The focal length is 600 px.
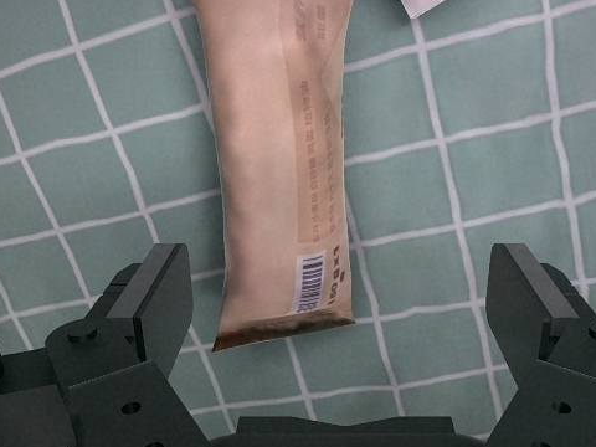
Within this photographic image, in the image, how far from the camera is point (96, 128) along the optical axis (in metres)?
0.282

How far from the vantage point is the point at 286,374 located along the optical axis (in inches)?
12.37

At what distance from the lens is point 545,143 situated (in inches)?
9.68

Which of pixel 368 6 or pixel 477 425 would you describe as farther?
pixel 477 425

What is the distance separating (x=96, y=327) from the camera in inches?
4.17

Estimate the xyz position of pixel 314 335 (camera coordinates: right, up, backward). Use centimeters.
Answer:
(0.9, -5.7, -30.2)

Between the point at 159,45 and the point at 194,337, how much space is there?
5.76 inches

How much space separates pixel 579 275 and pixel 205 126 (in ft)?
0.596

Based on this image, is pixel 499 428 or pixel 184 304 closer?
pixel 499 428

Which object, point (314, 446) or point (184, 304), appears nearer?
point (314, 446)

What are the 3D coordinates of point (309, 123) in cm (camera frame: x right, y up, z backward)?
(0.4, 3.6, -21.6)

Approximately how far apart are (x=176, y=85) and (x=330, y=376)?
0.163 m

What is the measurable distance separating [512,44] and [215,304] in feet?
0.604

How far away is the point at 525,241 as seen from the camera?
262 mm

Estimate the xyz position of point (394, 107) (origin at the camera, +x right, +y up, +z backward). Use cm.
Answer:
(4.1, 5.0, -25.3)

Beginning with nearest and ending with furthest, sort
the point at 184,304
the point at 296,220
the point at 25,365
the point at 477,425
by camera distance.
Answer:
the point at 25,365 → the point at 184,304 → the point at 296,220 → the point at 477,425

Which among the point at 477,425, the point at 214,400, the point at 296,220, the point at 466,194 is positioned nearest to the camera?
the point at 296,220

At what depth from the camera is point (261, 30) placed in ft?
0.664

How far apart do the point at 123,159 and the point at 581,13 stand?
0.679 feet

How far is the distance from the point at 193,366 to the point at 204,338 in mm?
21

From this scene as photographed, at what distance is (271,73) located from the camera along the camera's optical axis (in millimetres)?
206

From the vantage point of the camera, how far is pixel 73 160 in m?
0.290

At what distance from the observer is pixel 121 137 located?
0.281m
